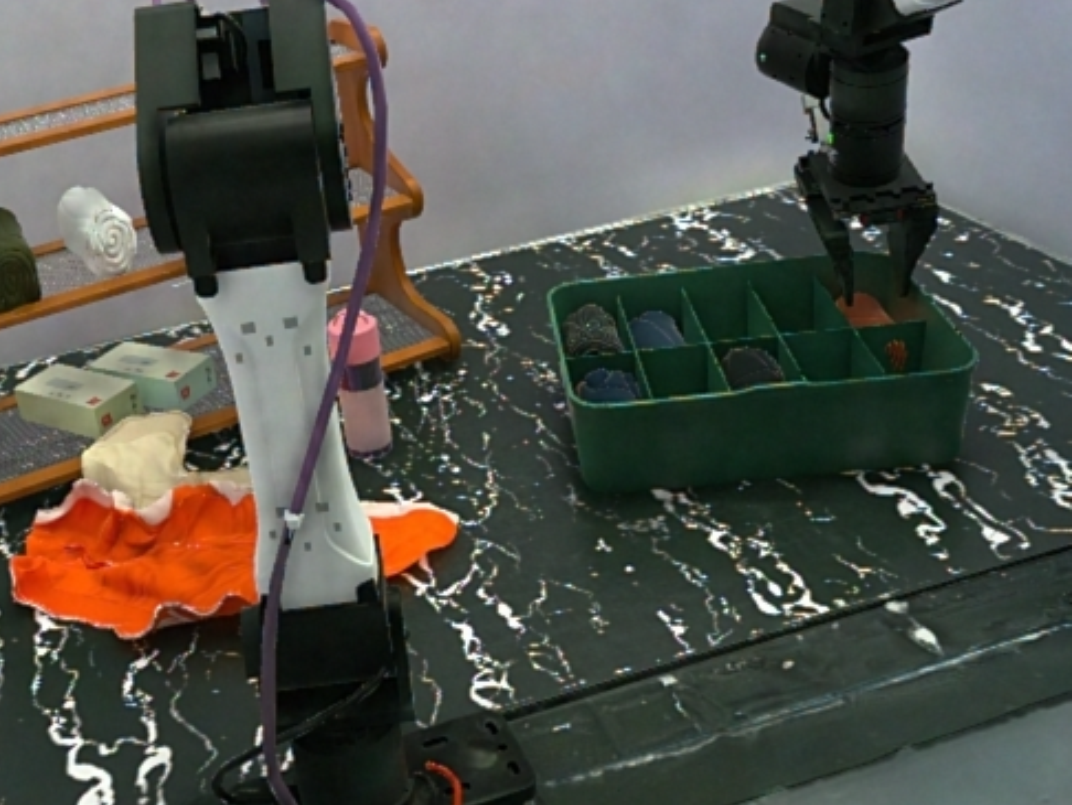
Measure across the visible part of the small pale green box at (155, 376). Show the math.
Actual span ≈ 12.1 cm
Edges: (88, 365), (213, 386)
Apparent span = sqrt((213 - 88)^2 + (386 - 365)^2) = 127 px
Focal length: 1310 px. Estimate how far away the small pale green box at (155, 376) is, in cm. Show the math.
Depth = focal length * actual span / apparent span = 1310 * 12.1 / 127 = 124.8 cm
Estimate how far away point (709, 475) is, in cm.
101.1
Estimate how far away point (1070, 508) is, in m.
0.933
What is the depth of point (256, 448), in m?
0.644
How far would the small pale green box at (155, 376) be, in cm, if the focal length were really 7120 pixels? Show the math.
Depth = focal length * actual span / apparent span = 7120 * 12.1 / 127 = 678.4 cm
